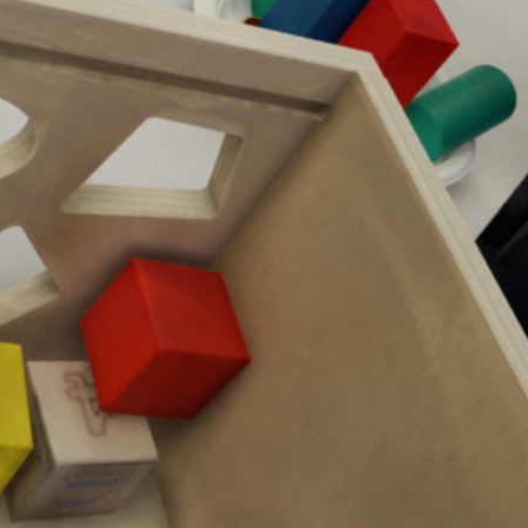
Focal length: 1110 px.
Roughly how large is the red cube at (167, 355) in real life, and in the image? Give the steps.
Actual size ≈ 4.5 cm
Edges: (145, 259), (183, 418)
Apparent size = √((183 − 145)² + (418 − 259)²) = 163 px
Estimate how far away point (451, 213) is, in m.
0.236
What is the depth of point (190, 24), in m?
0.242
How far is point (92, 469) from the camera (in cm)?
27.6
